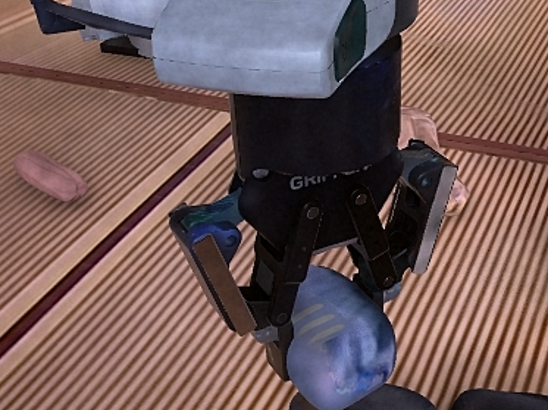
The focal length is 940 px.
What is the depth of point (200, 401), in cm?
58.1
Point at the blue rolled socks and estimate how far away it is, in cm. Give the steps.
Location: (363, 347)
Edges: (293, 335), (396, 347)
Size in the image = √((396 − 293)² + (347 − 335)²) = 104 px
Actual size ≈ 5.1 cm
Depth = focal length × actual size / size in the image = 940 × 5.1 / 104 = 46.1 cm
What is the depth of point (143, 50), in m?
1.049
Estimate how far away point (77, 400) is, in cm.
57.9
